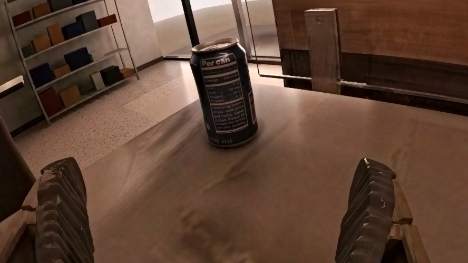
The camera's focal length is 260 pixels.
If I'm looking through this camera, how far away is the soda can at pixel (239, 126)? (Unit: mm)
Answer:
Its depth is about 293 millimetres.
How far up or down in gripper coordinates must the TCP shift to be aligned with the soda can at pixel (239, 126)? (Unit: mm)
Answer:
Move 65 millimetres down.
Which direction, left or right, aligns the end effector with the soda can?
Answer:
Right, no doubt.
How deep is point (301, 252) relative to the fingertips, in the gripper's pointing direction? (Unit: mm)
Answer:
Approx. 6 millimetres.
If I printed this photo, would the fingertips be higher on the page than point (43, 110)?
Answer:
No.
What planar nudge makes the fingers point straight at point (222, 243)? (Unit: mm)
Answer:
Adjust 3 millimetres right and 102 millimetres down.
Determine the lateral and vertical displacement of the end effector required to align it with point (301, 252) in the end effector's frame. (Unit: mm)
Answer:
Adjust 62 millimetres right and 91 millimetres down.
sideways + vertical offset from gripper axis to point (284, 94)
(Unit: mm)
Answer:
Move 103 millimetres right and 73 millimetres down.
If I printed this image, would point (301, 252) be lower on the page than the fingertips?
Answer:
Yes.
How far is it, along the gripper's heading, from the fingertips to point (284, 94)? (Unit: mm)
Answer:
Still 282 millimetres.
